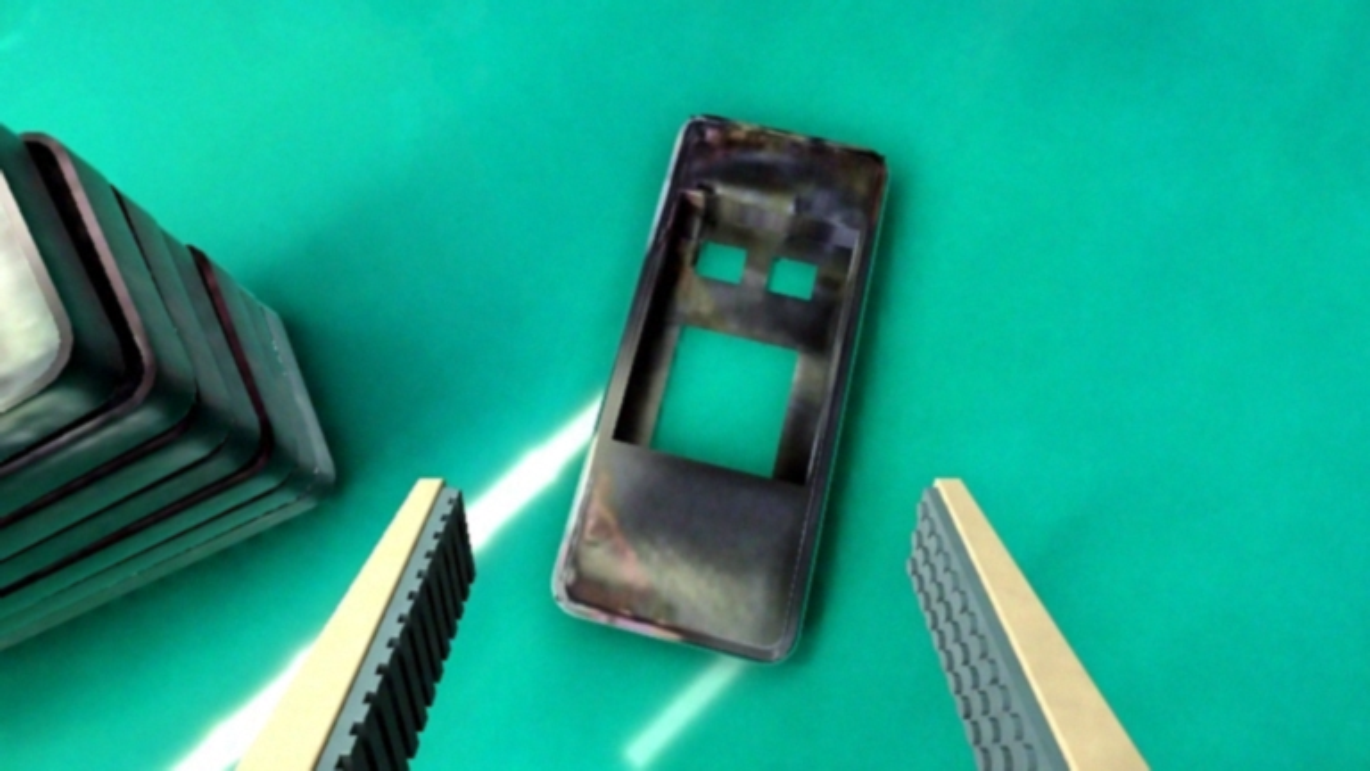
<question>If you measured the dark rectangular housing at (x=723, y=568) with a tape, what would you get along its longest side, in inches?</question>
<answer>5.0 inches</answer>
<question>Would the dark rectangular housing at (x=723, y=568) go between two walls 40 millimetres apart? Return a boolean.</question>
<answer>False</answer>
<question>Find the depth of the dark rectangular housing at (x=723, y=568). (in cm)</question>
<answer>17.0 centimetres</answer>
